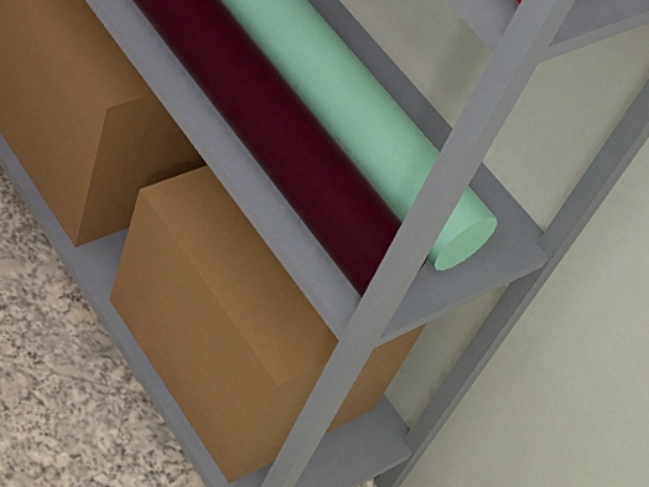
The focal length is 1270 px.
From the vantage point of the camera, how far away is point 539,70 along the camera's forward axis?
1672 mm

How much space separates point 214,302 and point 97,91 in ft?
1.261

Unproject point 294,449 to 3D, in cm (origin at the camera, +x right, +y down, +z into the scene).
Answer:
(-4.2, 27.8, 173.4)

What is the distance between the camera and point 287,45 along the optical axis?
5.620 feet

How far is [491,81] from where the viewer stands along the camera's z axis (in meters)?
1.197

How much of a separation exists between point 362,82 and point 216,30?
8.12 inches

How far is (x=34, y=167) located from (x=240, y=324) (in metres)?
0.614

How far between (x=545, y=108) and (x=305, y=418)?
1.695ft

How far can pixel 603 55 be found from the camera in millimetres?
1579

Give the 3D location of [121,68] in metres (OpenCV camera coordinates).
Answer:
(-0.320, -0.276, 1.974)

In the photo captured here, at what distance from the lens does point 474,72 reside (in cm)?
176.8

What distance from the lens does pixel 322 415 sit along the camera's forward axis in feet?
5.404

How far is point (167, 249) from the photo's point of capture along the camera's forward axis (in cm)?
190.6

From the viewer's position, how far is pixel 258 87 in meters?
1.622

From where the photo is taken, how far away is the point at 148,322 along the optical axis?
6.715ft

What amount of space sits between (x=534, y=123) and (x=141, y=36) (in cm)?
55.5

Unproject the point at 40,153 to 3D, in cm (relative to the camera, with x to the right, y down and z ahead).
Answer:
(-49.5, -15.7, 217.4)
